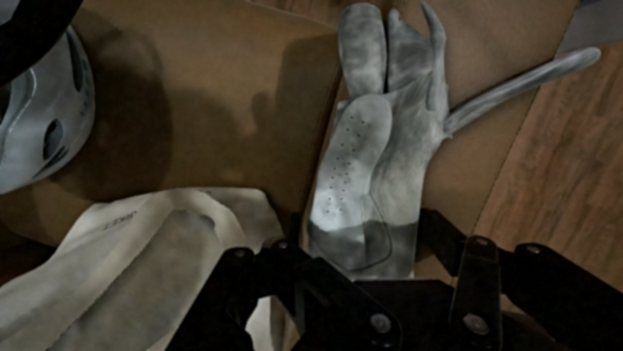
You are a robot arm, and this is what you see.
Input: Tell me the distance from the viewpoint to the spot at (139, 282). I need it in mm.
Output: ~227 mm
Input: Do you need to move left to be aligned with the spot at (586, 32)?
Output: No
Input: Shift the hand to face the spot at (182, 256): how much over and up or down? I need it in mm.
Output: Left by 174 mm and down by 84 mm
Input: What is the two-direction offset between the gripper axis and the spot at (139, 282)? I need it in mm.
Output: Left by 191 mm and down by 82 mm
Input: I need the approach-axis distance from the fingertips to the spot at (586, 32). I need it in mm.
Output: ~186 mm
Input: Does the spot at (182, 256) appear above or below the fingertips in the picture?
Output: Below
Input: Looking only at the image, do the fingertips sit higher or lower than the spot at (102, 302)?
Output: Higher
